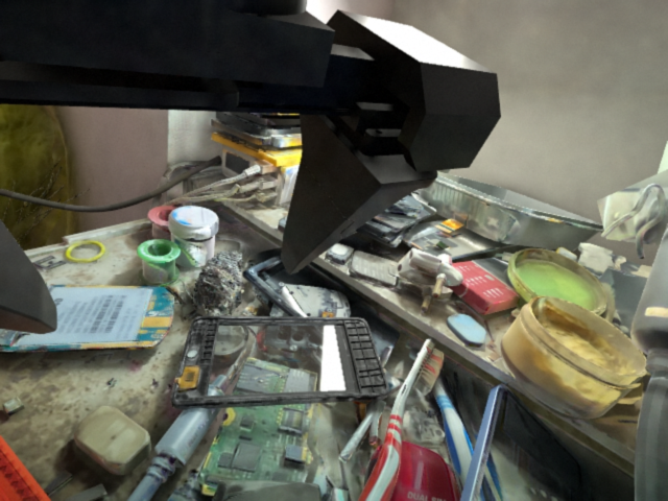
> Please estimate how far the clear plastic box seen at 507,221 lies from the white plug adapter seen at 439,273. [millimetres] Reply in plain English.
Best guess: 118 millimeters.
> In three-dimensional space, how far apart are the spot at pixel 317,492 and the yellowish round tub seen at 574,341 (millimetres)? Reply in plain English.
Around 195 millimeters.
> Let me check the distance from the spot at pixel 549,304 to the spot at pixel 223,281. [millimetres] Reply in plain English.
The distance is about 236 millimeters.
> Report the depth value at the yellowish round tub seen at 574,341. [millimetres] Reply in plain English.
Depth: 219 millimeters.
> how far away is the spot at pixel 347,167 from the spot at pixel 376,134
[millimetres] Reply in plain English.
That's roughly 14 millimeters.
> Can you tell how far the clear plastic box seen at 507,221 is from the camera (millimetres)? Reply in plain English.
310 millimeters or so.
> Give the 3D distance separating the spot at pixel 208,473 and the spot at pixel 548,302. [millimetres] Reply in plain English.
roughly 234 millimeters
> Looking at this photo, what's the depth of the spot at pixel 376,134 (millimetres)? Reply in plain English.
Looks like 103 millimeters.
